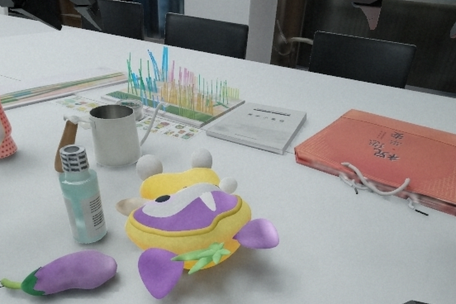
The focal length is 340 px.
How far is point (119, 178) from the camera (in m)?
0.556
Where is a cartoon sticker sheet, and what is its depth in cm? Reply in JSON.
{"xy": [83, 104], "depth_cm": 81.8}
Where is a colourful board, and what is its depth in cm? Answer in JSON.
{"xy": [204, 112], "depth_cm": 82.1}
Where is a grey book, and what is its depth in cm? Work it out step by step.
Position in the image: (259, 118)
Edge pixels: (219, 120), (296, 134)
Span in the image = sqrt((296 - 219)**2 + (134 - 120)**2) = 78 px
True span ~ 18.0 cm
Distance from the camera = focal length * true span / span in the image = 340 * 18.0 / 78 = 78.5 cm
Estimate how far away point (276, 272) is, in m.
0.410
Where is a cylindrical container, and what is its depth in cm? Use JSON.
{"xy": [119, 134], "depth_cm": 55.7}
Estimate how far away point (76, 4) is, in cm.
52.5
